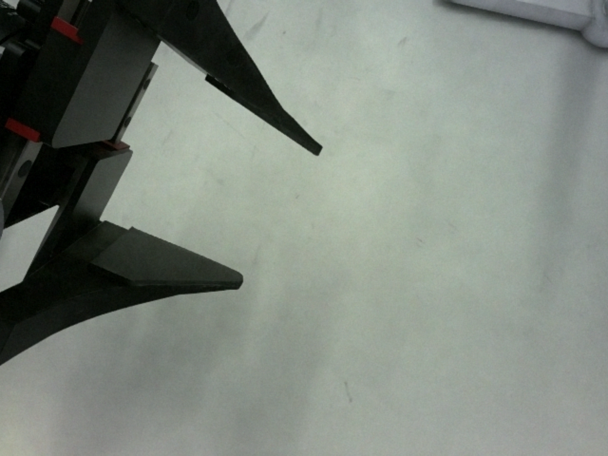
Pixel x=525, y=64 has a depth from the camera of 41 centimeters.
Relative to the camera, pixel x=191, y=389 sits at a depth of 35 centimeters.
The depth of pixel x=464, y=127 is 39 centimeters.
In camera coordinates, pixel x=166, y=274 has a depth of 18 centimeters.
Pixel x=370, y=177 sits 38 centimeters from the camera.
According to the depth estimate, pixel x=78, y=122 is 12 centimeters from the camera.
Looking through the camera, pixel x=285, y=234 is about 37 centimeters away.
